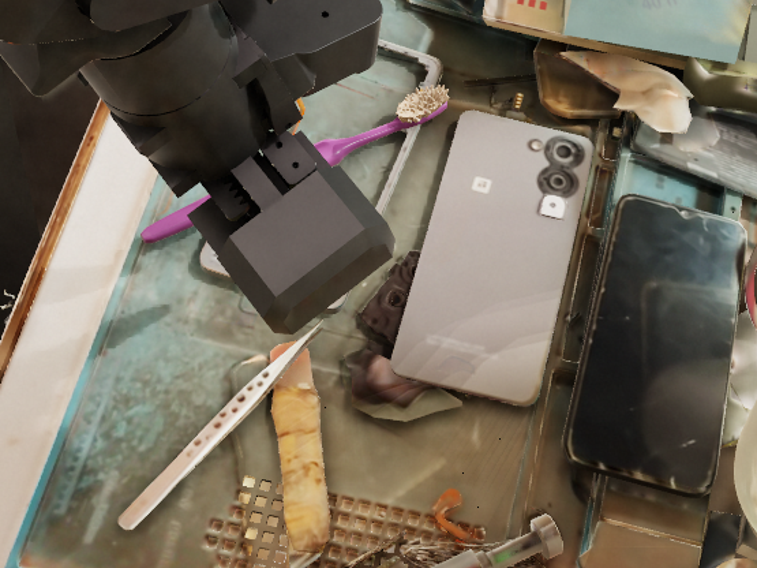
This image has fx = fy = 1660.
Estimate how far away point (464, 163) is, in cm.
85.9
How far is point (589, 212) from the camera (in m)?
0.86
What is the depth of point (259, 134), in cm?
67.9
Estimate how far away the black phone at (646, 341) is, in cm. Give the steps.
Actual size ≈ 7.2 cm
Edges: (586, 328), (732, 361)
Size in pixels = √((732 - 586)² + (361 - 328)²) = 150 px
Distance from the camera = focal length × actual size / size in pixels = 1660 × 7.2 / 150 = 79.7 cm
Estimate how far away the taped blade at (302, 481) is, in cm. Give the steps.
Actual size ≈ 9.7 cm
Edges: (292, 363), (309, 565)
Size in pixels = √((309 - 292)² + (565 - 363)²) = 203 px
Distance from the camera = focal length × actual size / size in pixels = 1660 × 9.7 / 203 = 79.3 cm
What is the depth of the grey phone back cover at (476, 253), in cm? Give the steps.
Actual size ≈ 7.2 cm
Edges: (424, 241), (565, 274)
Size in pixels = √((565 - 424)² + (274 - 241)²) = 145 px
Distance from the camera = focal length × actual size / size in pixels = 1660 × 7.2 / 145 = 82.4 cm
